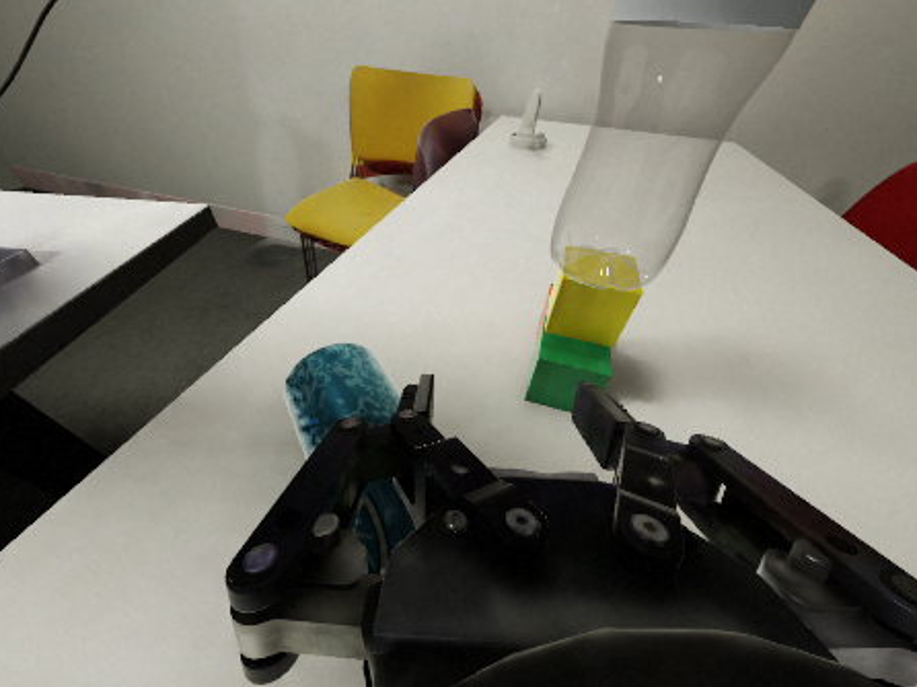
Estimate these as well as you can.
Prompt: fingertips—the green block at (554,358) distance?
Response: Around 77 mm.

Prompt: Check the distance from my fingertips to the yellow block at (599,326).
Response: Around 105 mm.

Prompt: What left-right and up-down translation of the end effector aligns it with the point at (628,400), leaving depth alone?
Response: 117 mm right; 53 mm down.

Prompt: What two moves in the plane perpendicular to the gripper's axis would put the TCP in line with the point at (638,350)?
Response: 150 mm right; 29 mm down.

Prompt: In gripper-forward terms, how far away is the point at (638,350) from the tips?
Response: Around 144 mm.

